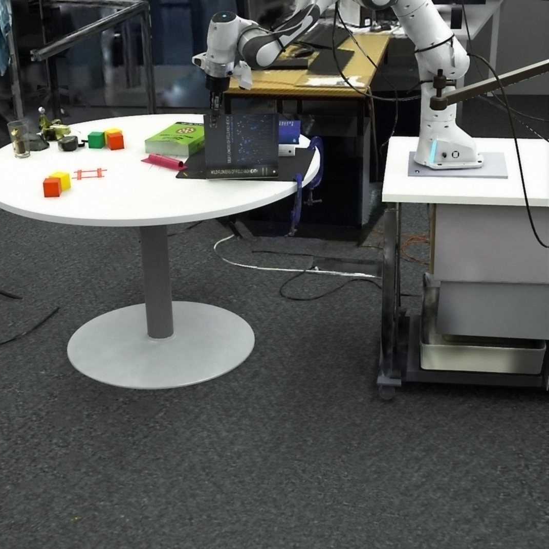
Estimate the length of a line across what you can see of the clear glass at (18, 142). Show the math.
Actual size: about 13.5 cm
Opposite edges: (17, 120), (20, 157)
Size in the image = sqrt((20 - 17)^2 + (157 - 120)^2) = 37 px
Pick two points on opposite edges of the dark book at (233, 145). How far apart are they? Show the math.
Actual size: about 23.6 cm
Opposite edges: (205, 147), (278, 144)
Size in the image = sqrt((278 - 205)^2 + (147 - 144)^2) = 73 px
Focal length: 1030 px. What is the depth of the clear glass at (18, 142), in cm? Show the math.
Distance = focal length * actual size / size in the image = 1030 * 13.5 / 37 = 375.8 cm
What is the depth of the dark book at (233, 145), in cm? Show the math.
Distance = focal length * actual size / size in the image = 1030 * 23.6 / 73 = 333.0 cm
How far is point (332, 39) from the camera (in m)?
3.299
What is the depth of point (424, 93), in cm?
326.3
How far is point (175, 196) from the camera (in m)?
3.274
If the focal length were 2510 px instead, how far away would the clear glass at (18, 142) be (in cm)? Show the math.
Distance = focal length * actual size / size in the image = 2510 * 13.5 / 37 = 915.8 cm
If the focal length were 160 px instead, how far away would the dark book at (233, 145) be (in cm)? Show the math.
Distance = focal length * actual size / size in the image = 160 * 23.6 / 73 = 51.7 cm
